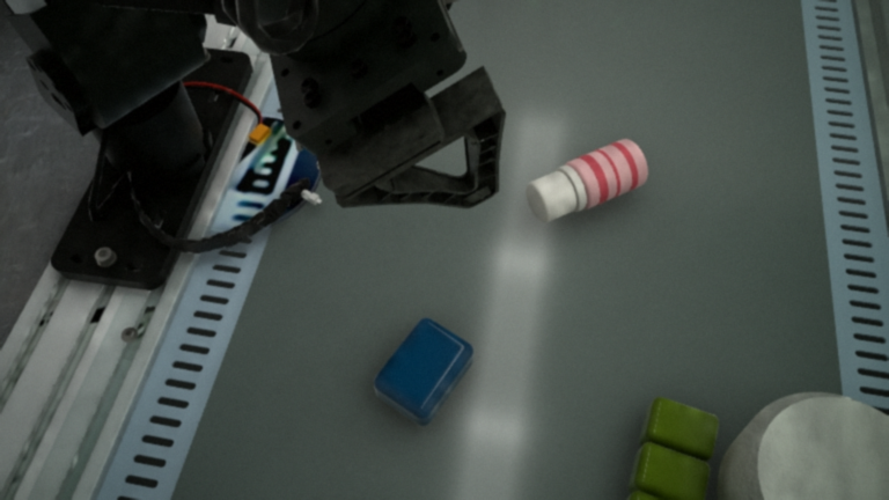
**need width of the striped bottle
Give it in centimetres. Tell me briefly.**
A grasp on the striped bottle requires a jaw opening of about 3.2 cm.

**What is the maximum extent of the striped bottle in centimetres? Tell me briefly.**
The real-world length of the striped bottle comes to approximately 7.7 cm.

